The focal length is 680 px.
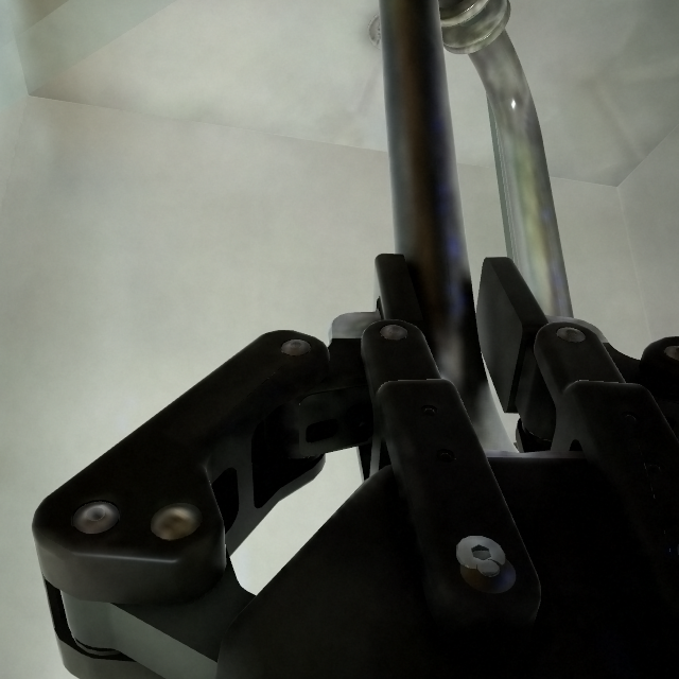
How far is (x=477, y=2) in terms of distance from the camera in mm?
267

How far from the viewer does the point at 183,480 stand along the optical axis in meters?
0.090

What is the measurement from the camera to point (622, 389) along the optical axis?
0.104 m

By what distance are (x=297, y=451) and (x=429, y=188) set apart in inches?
3.18

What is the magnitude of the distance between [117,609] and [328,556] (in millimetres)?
26

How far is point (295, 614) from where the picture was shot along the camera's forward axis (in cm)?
7.6

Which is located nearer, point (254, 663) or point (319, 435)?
point (254, 663)

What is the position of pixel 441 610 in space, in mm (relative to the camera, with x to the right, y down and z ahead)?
(11, 29, 73)

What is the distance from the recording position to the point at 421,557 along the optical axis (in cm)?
7.9

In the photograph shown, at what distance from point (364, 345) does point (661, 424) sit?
5.1 centimetres

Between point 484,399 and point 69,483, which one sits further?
point 484,399

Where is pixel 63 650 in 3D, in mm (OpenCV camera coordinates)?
(-37, 42, 92)

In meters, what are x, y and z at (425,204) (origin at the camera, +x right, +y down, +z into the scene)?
(0.022, -0.034, 0.171)

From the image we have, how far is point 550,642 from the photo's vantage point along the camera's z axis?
0.074 meters

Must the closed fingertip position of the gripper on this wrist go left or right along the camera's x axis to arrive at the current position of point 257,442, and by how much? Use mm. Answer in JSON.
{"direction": "left", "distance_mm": 41}

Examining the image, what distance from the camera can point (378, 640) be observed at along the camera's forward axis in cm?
7.3

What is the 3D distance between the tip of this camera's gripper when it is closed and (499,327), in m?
0.024

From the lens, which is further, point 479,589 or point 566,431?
point 566,431

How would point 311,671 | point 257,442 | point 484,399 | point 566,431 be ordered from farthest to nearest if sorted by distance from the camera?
1. point 484,399
2. point 257,442
3. point 566,431
4. point 311,671

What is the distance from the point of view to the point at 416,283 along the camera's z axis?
0.163m

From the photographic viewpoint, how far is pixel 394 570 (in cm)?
8.2

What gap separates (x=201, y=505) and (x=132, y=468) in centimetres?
1.2

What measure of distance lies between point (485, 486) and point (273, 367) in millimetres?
44

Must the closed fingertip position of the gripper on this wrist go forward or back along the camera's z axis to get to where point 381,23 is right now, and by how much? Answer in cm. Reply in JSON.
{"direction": "forward", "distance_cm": 3.5}

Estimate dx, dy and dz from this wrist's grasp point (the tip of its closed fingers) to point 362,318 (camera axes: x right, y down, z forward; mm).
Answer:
(-20, 8, -30)

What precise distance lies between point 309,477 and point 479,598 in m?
0.060

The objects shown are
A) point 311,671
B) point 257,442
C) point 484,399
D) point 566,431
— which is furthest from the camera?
point 484,399
